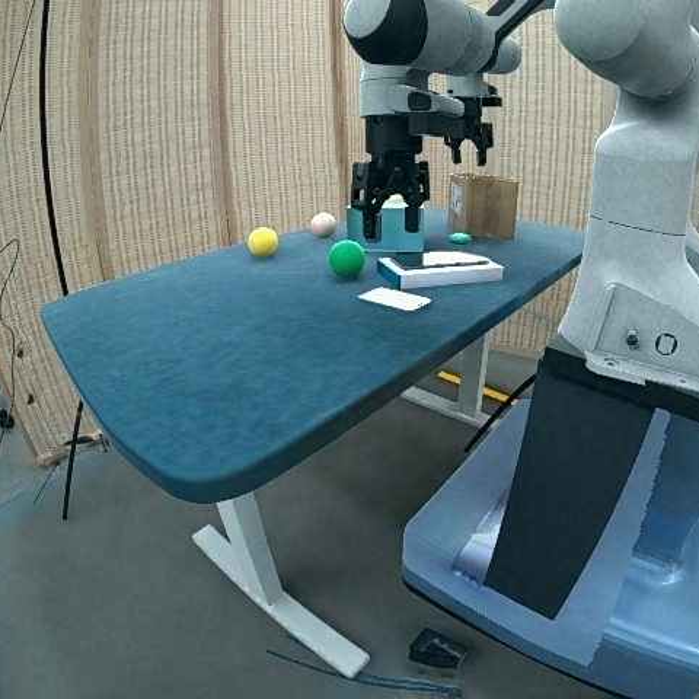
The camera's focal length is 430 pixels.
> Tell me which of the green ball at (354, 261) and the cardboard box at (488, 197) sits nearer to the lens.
The green ball, by the look of it.
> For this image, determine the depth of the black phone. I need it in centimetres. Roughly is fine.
68 cm.
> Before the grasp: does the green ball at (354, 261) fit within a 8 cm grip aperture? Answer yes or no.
Yes
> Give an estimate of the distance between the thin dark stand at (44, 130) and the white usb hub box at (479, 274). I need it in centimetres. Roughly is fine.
That's roughly 113 cm.
